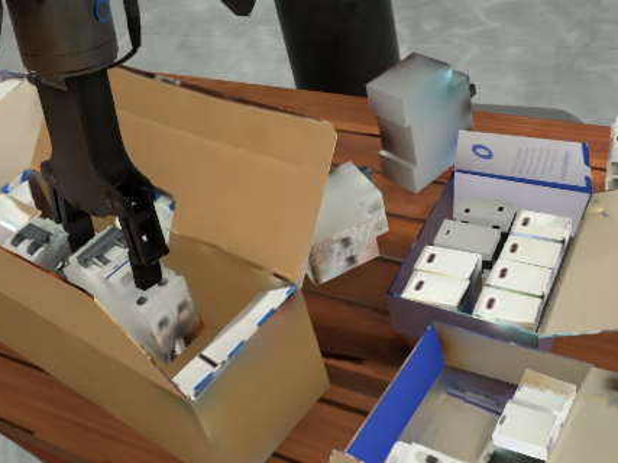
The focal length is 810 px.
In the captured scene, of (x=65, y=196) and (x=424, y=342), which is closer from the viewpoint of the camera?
(x=424, y=342)

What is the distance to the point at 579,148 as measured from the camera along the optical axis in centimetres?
52.1

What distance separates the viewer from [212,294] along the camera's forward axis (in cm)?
55.7

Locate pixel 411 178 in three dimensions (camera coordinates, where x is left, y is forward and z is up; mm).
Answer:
(-82, 650, 42)

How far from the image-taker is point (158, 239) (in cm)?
52.4

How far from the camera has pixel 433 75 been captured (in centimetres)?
61.2

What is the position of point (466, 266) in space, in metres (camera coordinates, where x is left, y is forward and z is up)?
(-0.103, 0.527, -0.023)

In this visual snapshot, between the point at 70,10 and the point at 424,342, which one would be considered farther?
the point at 424,342

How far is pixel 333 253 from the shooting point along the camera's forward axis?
1.943ft

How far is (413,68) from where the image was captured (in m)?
0.626

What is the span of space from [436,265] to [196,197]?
0.536ft

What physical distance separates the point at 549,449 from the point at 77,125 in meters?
0.327

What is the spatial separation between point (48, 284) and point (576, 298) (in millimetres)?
301

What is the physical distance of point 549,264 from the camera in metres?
0.516

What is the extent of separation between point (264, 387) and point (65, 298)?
0.135 meters

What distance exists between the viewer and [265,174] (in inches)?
19.37

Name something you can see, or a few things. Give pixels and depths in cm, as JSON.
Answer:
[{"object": "switch", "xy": [523, 281], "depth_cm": 50.8}, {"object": "circuit breaker", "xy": [418, 126], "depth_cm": 62.4}]

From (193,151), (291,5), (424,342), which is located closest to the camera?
(424,342)
